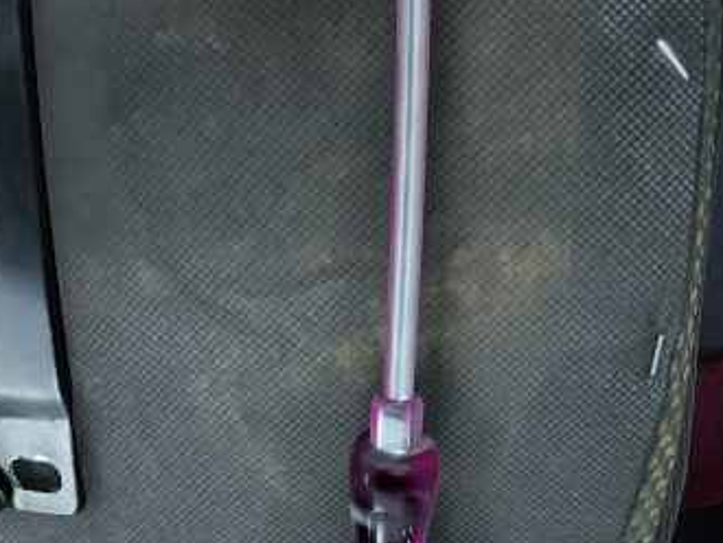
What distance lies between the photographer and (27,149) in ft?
0.562

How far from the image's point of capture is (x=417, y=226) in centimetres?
16.2

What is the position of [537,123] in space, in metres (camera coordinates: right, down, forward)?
(0.035, -0.029, 0.165)

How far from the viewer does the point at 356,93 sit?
16.5 cm

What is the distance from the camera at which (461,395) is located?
186 mm

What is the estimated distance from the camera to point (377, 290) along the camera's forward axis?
0.179 meters

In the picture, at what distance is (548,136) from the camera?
0.543 feet

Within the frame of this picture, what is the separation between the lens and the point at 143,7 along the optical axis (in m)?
0.162

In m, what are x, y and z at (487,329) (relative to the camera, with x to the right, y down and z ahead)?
(0.027, 0.012, 0.181)

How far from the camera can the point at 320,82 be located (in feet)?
0.542

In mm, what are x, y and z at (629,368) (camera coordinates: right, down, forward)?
(59, 21, 182)

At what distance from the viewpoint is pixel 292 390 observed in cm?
18.9
